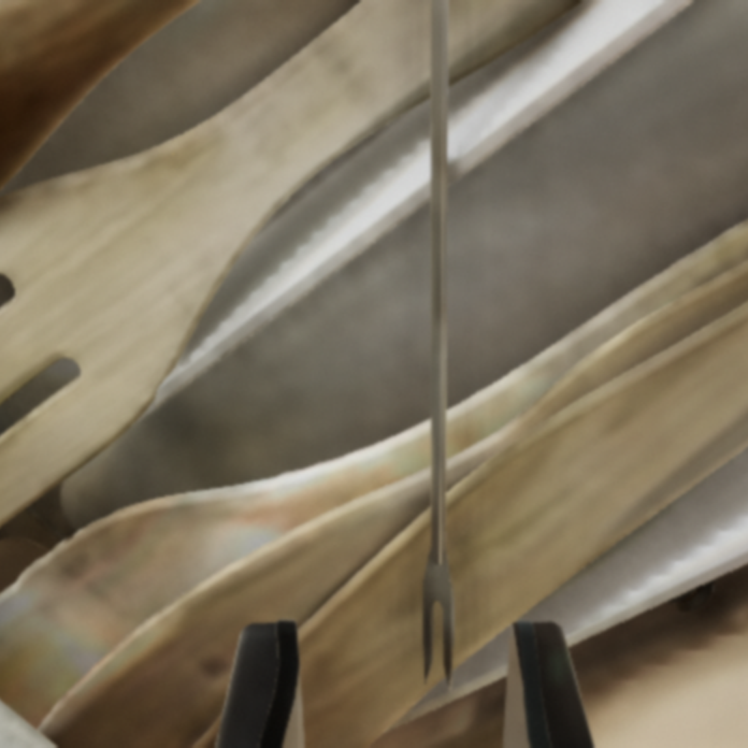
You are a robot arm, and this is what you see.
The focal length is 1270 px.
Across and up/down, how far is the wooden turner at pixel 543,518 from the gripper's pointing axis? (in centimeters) 3.0 cm to the right and 2.3 cm down
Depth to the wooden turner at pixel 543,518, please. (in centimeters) 25.5 cm
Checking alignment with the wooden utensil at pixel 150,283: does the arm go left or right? left
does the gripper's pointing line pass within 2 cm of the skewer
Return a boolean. false
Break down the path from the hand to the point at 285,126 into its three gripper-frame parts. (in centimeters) 2.1 cm to the left, 5.4 cm up and 10.3 cm forward
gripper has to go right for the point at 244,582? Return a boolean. false
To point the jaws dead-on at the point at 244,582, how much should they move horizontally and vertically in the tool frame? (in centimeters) 3.3 cm to the left and 4.5 cm down
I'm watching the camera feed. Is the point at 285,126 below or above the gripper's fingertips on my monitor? above
